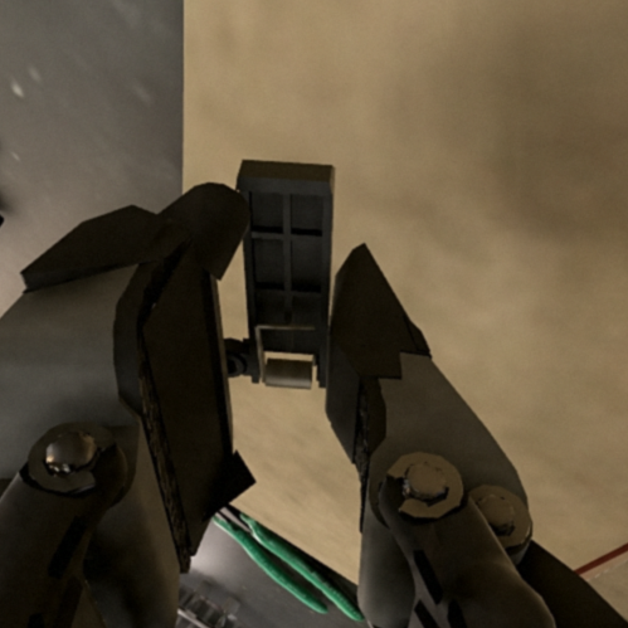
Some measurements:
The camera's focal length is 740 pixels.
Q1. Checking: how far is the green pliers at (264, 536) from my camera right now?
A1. 15.4 inches

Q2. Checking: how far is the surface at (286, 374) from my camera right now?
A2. 5.6 inches

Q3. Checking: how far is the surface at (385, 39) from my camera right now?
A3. 5.1 inches

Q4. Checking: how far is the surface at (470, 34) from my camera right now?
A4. 4.7 inches

